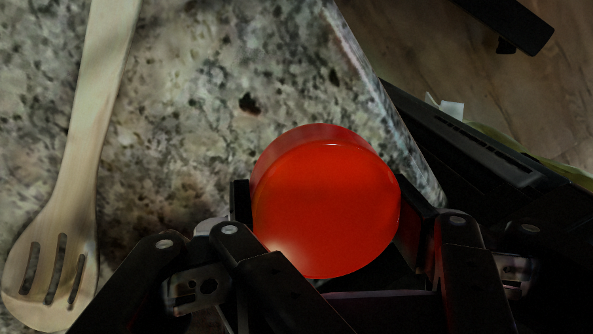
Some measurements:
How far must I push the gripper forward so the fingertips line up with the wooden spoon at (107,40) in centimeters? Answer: 7.7 centimetres
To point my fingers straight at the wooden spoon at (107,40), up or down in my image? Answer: up
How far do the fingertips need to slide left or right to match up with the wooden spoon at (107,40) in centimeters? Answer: left by 9.8 centimetres
